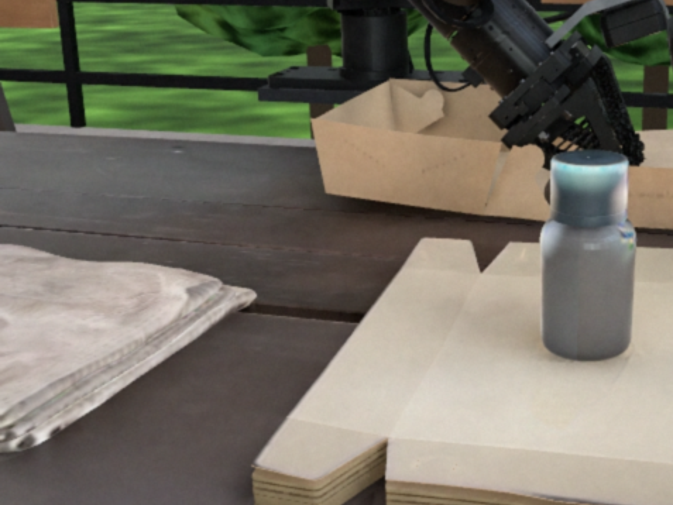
The real-world width of the small grey bottle at (593, 285) is close to 3.9cm.
The length of the small grey bottle at (593, 285) is about 5.8cm.
The camera sees the small grey bottle at (593, 285) at a depth of 50.6cm.
